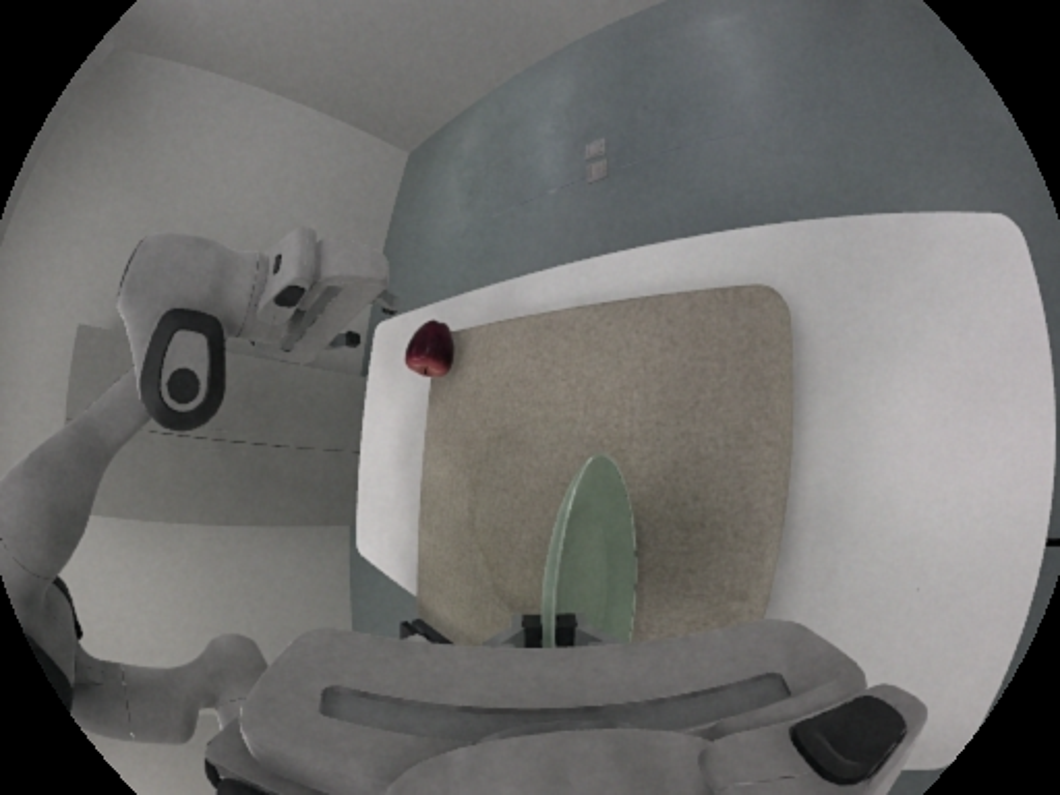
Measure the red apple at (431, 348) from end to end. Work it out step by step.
Real size ≈ 7.7 cm
Endpoints: (422, 376), (440, 323)
Size in pixels = √((440 − 422)² + (376 − 323)²) = 56 px
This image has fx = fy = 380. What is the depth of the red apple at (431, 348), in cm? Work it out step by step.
Depth = focal length × real size / size in pixels = 380 × 7.7 / 56 = 52.2 cm
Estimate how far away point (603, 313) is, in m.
0.375
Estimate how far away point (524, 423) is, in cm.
42.2
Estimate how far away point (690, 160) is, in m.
1.106
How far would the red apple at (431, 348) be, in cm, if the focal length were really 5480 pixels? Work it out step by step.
Depth = focal length × real size / size in pixels = 5480 × 7.7 / 56 = 753.5 cm
